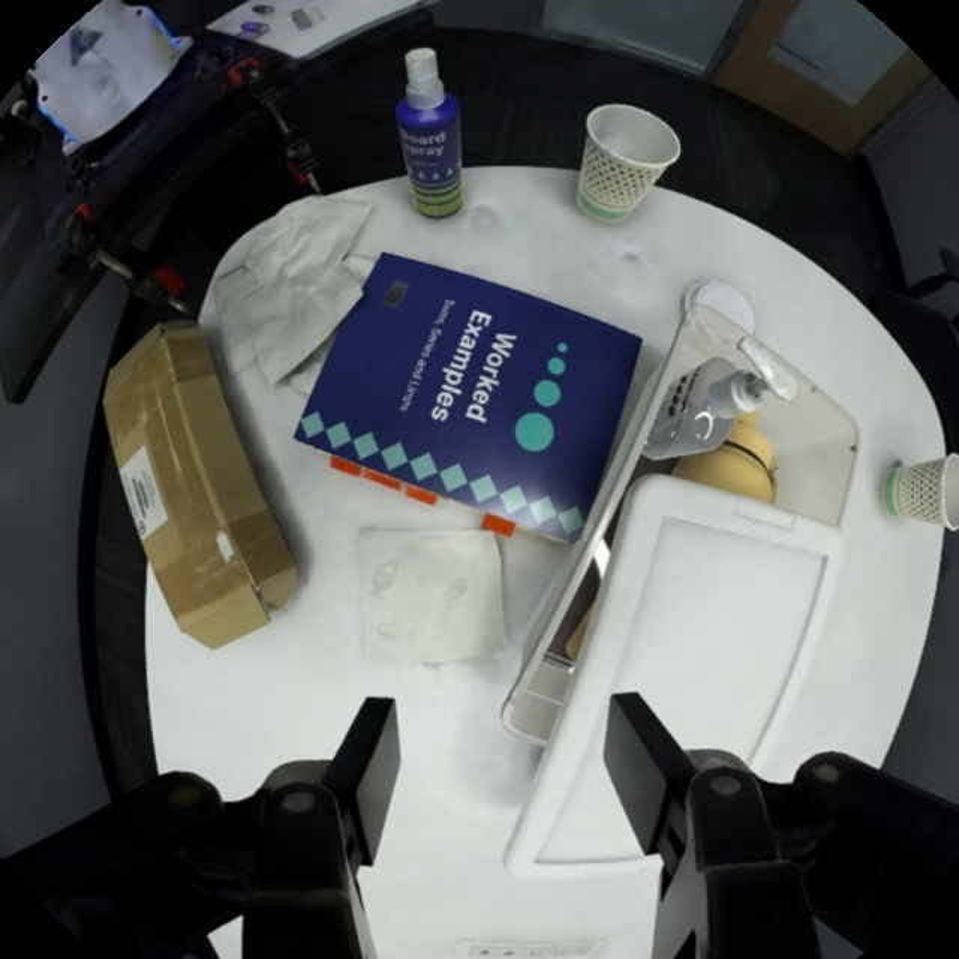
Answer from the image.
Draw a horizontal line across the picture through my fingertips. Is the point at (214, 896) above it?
No.
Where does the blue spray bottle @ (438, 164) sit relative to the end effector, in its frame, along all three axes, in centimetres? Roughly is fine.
It needs 4 cm left, 33 cm up and 19 cm forward.
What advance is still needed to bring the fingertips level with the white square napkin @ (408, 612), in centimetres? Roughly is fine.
26 cm.
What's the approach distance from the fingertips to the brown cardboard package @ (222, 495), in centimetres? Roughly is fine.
Around 21 cm forward.
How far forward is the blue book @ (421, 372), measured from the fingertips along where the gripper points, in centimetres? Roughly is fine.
23 cm ahead.
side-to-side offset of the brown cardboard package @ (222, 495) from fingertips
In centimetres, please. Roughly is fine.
Should be 22 cm left.
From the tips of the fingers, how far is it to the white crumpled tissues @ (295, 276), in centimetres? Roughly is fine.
Something like 41 cm.
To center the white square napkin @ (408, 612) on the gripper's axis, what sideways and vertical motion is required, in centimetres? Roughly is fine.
To center the white square napkin @ (408, 612) on the tool axis, the gripper moves 7 cm left and 5 cm down.
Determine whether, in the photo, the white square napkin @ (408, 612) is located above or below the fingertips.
In the photo, the white square napkin @ (408, 612) is above the fingertips.
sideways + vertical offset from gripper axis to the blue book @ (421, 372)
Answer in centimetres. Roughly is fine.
The alignment correction needed for the blue book @ (421, 372) in gripper coordinates is 5 cm left and 15 cm up.
